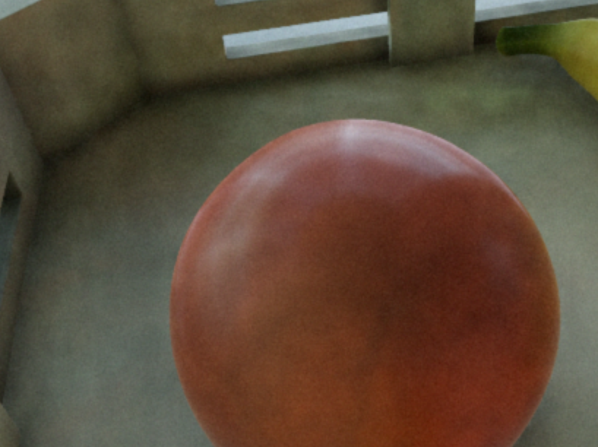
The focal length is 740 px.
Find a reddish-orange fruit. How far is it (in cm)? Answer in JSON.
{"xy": [325, 374], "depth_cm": 10.6}
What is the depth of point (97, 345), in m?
0.180
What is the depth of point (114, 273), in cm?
19.7
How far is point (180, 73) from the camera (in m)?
0.255
